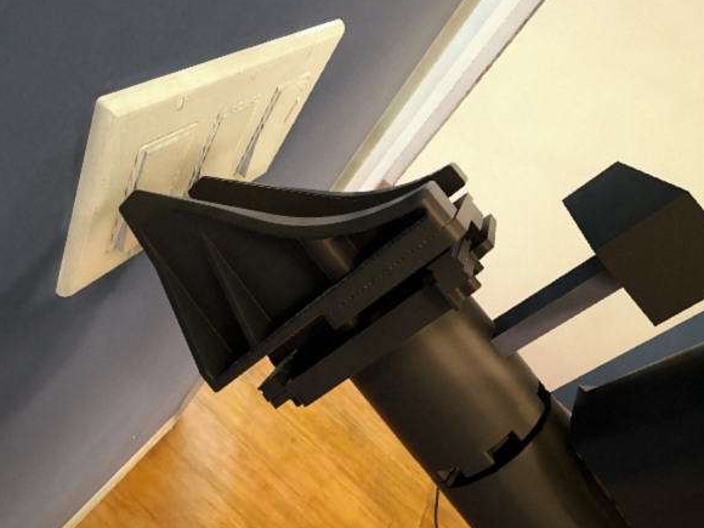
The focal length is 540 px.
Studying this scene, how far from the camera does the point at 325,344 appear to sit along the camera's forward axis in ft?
0.684

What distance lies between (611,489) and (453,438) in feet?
0.157

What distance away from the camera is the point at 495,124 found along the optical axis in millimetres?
1405

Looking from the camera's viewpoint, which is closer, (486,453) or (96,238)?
(486,453)

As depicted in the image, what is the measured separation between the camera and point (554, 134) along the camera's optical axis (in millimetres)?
1352

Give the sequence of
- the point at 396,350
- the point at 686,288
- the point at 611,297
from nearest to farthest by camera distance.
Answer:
the point at 686,288 → the point at 396,350 → the point at 611,297

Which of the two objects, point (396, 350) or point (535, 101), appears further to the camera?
point (535, 101)

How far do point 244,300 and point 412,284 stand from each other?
0.060 meters

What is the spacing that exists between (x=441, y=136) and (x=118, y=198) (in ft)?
4.483

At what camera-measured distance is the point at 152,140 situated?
195mm

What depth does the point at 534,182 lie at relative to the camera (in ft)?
4.711

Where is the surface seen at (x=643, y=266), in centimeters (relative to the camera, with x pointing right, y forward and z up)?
(7.4, 14.0, -0.1)

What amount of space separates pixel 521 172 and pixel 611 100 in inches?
10.61

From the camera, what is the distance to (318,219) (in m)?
0.175

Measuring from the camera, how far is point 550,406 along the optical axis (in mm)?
197

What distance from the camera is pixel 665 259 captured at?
0.453 feet

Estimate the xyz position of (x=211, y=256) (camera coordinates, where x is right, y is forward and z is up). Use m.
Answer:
(-0.050, 0.187, 0.003)
